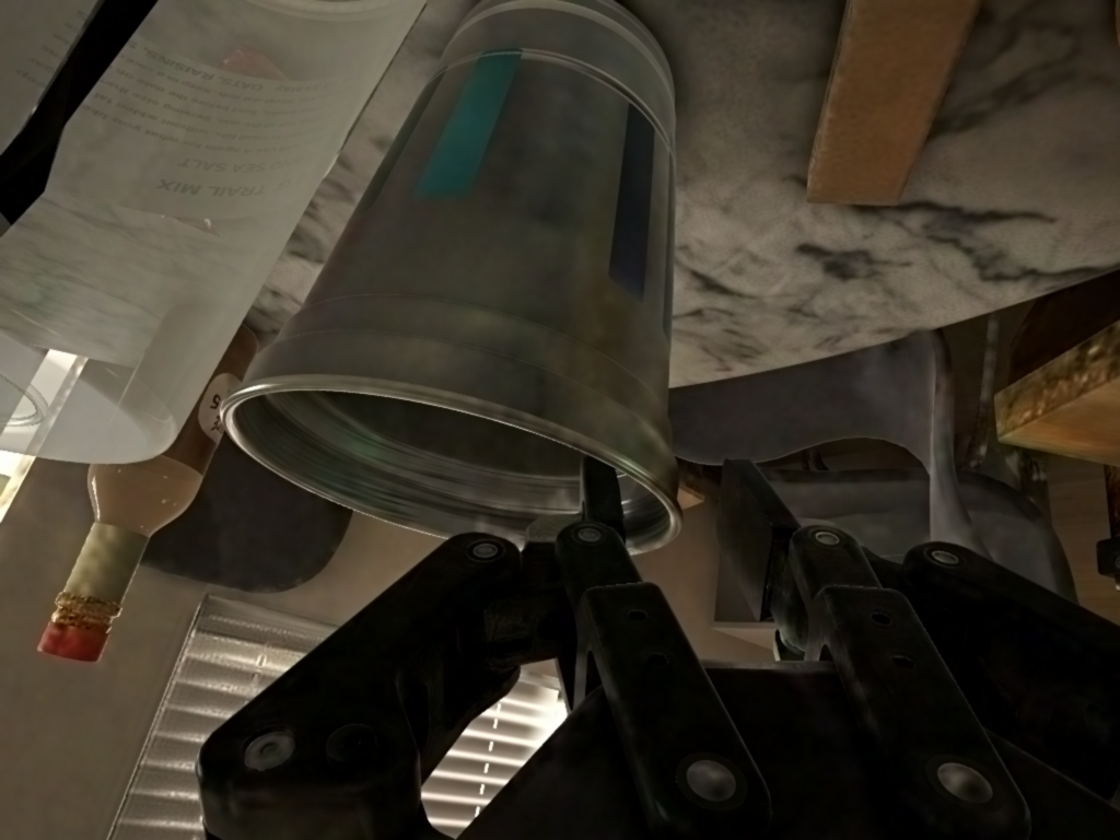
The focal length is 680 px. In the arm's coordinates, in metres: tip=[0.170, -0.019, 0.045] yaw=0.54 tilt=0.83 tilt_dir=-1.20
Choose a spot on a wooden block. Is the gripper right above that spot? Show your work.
Wooden block: pixel (859, 114)
Spot straight below the gripper: (704, 169)
Offset right in the image ≈ 0.030 m
Offset up in the image ≈ 0.040 m
Image right, in the arm's axes = (cos(yaw), sin(yaw)) = (cos(0.54), sin(0.54)) = (0.858, 0.514)
Image up, in the arm's axes = (-sin(yaw), cos(yaw)) = (-0.514, 0.858)
Move = offset right * image right + offset up * image up = 0.030 * (0.858, 0.514) + 0.040 * (-0.514, 0.858) = (0.005, 0.050) m
Goal = tip + move = (0.170, -0.019) + (0.005, 0.050) = (0.175, 0.031) m
Distance to move = sqrt(0.005^2 + 0.050^2) = 0.050 m
Lined up (within 0.02 m)? 0.050 >= 0.02, so no
